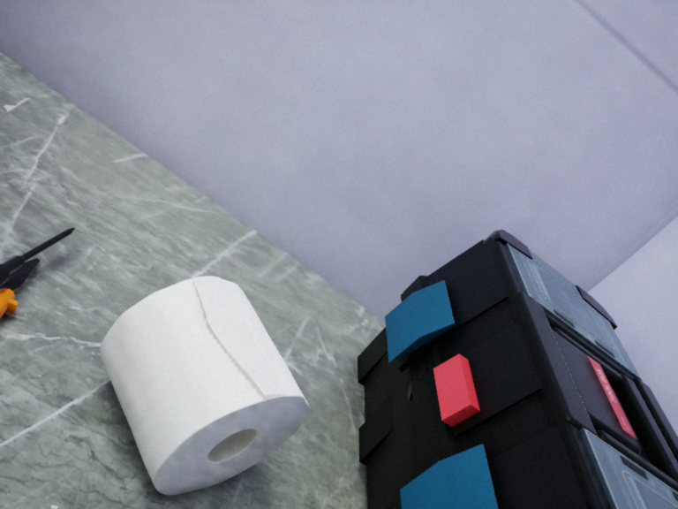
[request] From this vantage point, how far off is the white paper towel roll seen at <194, 395>?
[1] 42cm
[2] 5cm
[3] 21cm
[4] 11cm
[reply] 1
[request] Say whether point <629, 24> sits closer to the lens than point <229, 416> does.
[1] Yes
[2] No
[reply] 2
[request] Which one is closer up, point <480, 140> or point <8, 397>?
[1] point <8, 397>
[2] point <480, 140>
[reply] 1
[request] Find out if point <285, 222> is farther than 110cm from the camera
[1] No
[2] Yes
[reply] 1
[request] What's the camera's distance to point <47, 87>?
[1] 75cm
[2] 53cm
[reply] 1
[request] How far does point <385, 391> lie from the point of view of this shot?
[1] 66cm
[2] 95cm
[3] 47cm
[reply] 1
